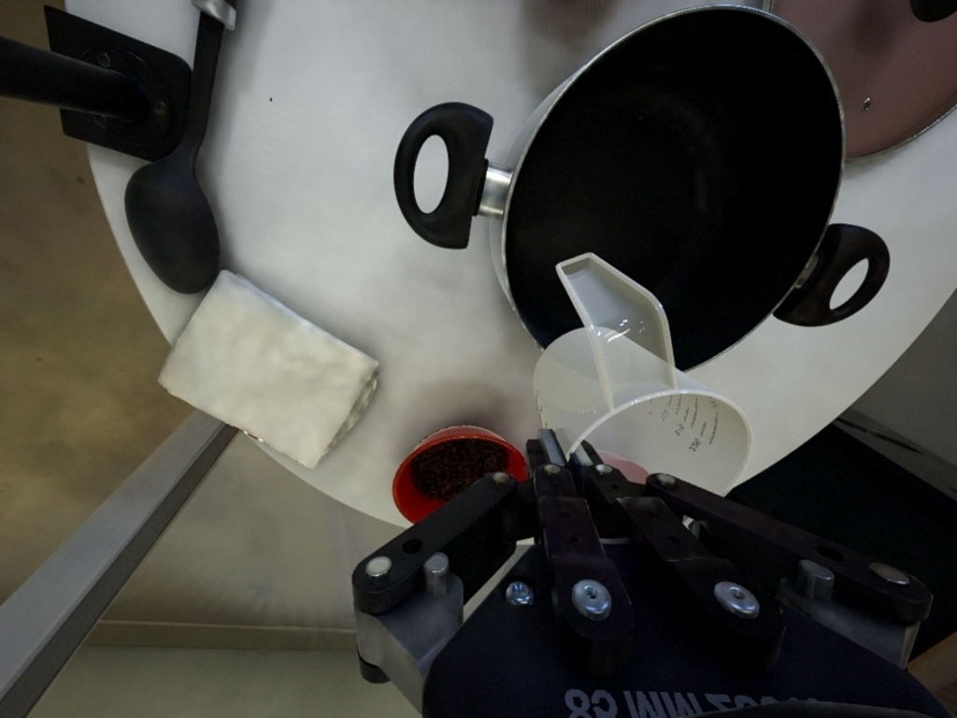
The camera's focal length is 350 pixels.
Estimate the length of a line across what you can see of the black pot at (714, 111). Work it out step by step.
Real span ≈ 25.0 cm
Edges: (491, 254), (845, 136)
Span in pixels = √((845 − 491)² + (254 − 136)²) = 373 px
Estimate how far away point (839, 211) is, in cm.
36.5
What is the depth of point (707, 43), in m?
0.233
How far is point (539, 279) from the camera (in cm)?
35.9
